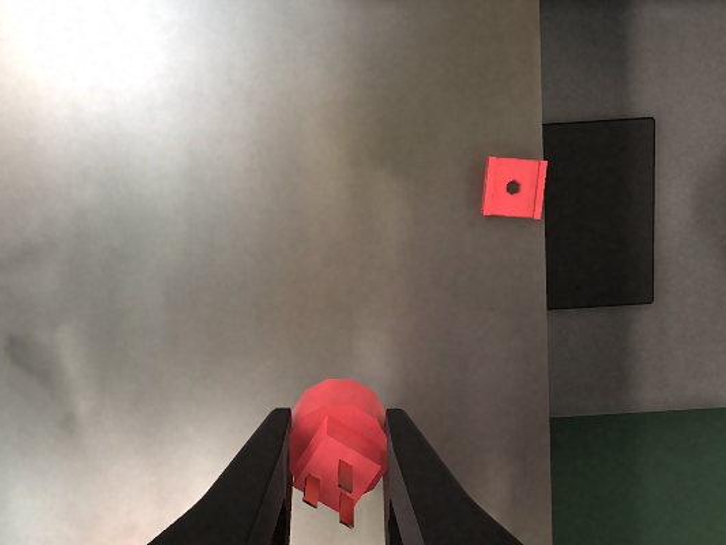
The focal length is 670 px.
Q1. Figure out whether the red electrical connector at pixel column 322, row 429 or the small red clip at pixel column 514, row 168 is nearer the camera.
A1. red electrical connector

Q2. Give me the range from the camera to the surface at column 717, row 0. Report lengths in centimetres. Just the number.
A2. 68.1

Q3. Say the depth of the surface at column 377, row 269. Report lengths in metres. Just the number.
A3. 0.163

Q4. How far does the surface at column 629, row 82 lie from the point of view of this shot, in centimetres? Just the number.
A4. 69.1

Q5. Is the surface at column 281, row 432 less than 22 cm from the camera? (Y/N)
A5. Y.

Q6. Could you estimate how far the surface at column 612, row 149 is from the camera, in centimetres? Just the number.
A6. 69.5

